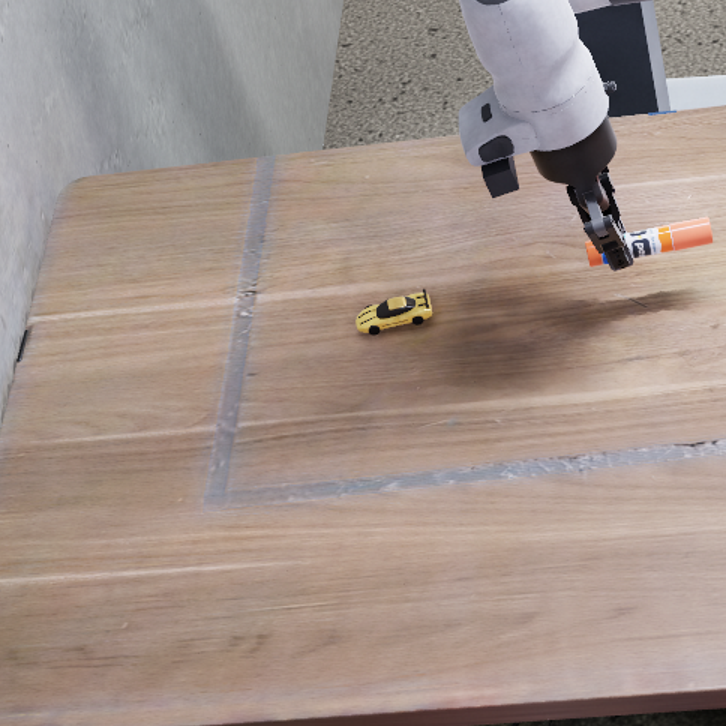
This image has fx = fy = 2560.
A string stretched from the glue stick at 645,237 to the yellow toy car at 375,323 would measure 1ft.
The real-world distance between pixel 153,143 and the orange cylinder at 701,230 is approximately 3ft.
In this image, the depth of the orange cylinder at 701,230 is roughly 8ft.
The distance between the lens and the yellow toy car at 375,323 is 8ft.
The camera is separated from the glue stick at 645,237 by 8ft.
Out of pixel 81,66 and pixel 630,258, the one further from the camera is pixel 81,66.
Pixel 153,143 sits 10ft from the camera.
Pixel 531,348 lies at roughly 8ft from the camera.
